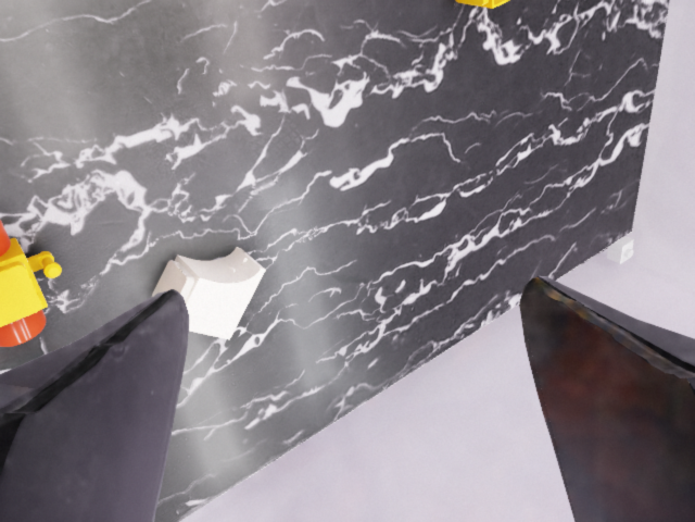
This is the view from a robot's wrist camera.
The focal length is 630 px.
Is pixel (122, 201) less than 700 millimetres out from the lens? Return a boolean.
True
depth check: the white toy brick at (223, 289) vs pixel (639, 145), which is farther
Pixel (639, 145)
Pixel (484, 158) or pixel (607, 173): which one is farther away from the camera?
Pixel (607, 173)
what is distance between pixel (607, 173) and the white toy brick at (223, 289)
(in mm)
421 millimetres
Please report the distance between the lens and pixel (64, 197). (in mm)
319 millimetres
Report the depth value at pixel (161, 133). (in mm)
335 millimetres
